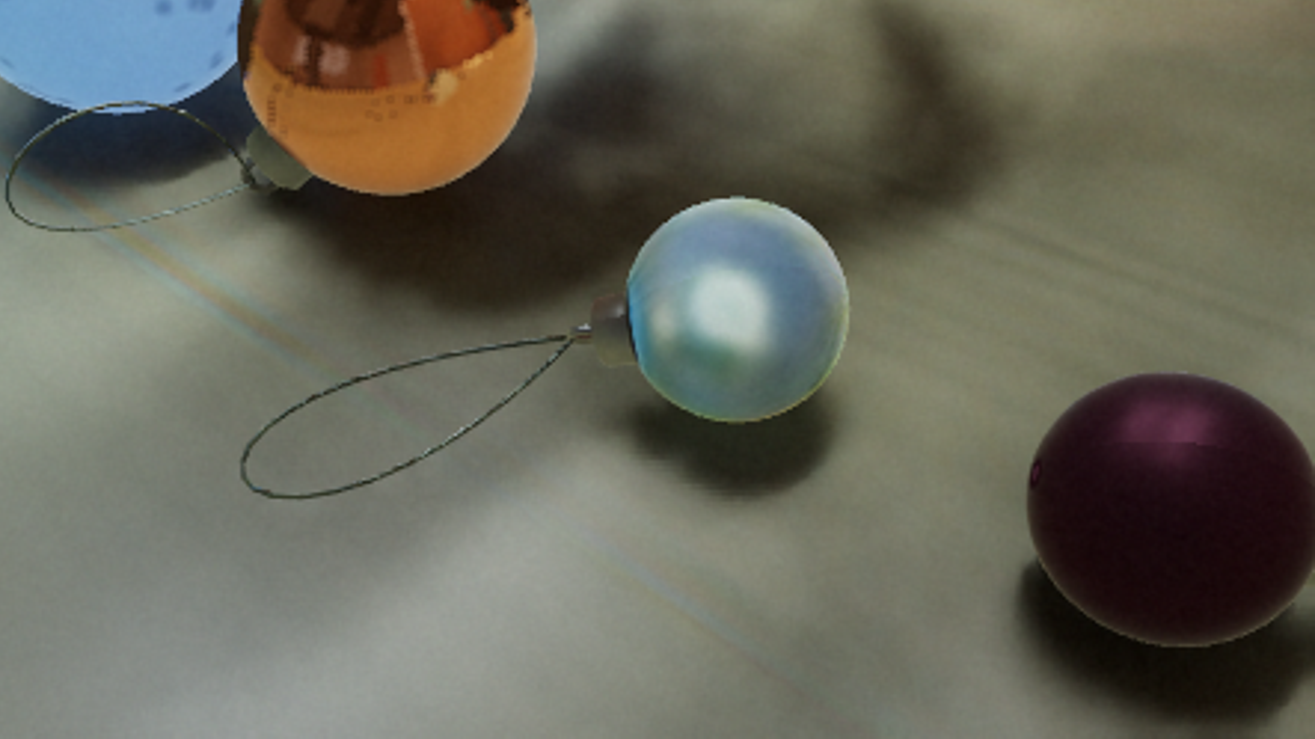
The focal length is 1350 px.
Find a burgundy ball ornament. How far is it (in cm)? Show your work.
Pixel: (1111, 488)
Endpoints: (1169, 371), (1169, 646)
Apparent span = 646 − 371 = 275 px
Actual span ≈ 2.7 cm
Distance from the camera = focal length × actual span ÷ apparent span = 1350 × 2.7 ÷ 275 = 13.3 cm
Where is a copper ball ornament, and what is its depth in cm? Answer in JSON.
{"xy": [348, 51], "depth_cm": 18.9}
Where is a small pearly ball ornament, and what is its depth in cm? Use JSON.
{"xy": [770, 307], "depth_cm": 15.3}
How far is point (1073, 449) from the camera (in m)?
0.13
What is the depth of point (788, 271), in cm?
15.4
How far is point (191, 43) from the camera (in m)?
0.22
